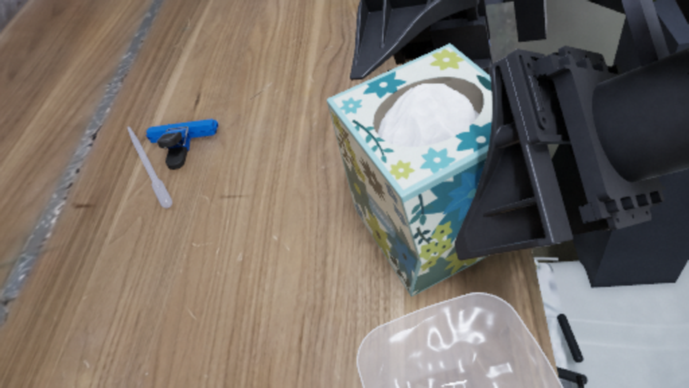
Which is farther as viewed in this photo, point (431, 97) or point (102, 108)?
point (102, 108)

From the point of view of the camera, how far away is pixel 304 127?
1.918 ft

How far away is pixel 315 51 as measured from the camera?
678 millimetres

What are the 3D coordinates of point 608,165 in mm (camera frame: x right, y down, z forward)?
(134, -15, 275)

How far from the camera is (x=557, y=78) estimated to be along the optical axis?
279 mm

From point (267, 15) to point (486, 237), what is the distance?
551 mm

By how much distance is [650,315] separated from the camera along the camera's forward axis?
2.970 ft

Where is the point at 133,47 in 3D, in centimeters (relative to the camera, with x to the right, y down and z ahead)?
(-29.3, -20.3, 75.2)

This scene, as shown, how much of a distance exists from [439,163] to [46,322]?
0.36 meters

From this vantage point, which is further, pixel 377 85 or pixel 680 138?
pixel 377 85

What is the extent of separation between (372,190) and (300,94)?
0.841 feet

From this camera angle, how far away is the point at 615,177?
0.906 ft

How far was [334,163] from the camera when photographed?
54.1cm

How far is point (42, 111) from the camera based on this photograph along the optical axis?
68.0 cm

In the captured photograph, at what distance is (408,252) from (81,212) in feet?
1.15

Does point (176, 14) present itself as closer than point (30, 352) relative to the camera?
No

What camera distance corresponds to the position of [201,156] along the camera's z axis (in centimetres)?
57.7
